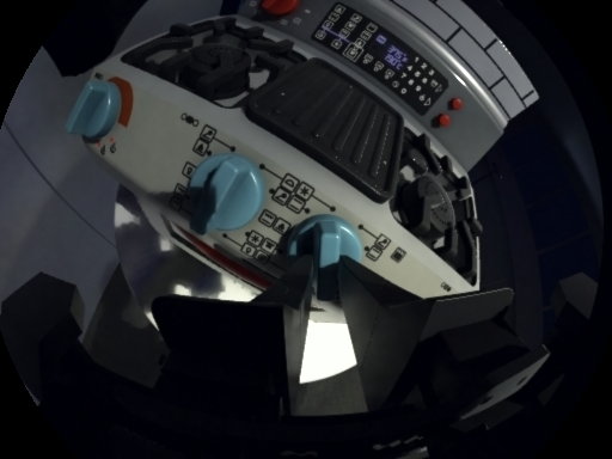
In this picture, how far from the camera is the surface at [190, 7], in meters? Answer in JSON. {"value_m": 0.467}
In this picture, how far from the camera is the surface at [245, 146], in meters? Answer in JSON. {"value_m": 0.105}
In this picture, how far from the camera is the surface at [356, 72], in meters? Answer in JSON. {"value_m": 0.200}
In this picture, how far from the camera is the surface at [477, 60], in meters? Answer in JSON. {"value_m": 0.147}
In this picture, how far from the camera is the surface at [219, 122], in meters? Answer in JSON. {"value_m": 0.103}
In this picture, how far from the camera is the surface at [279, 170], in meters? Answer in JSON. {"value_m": 0.110}
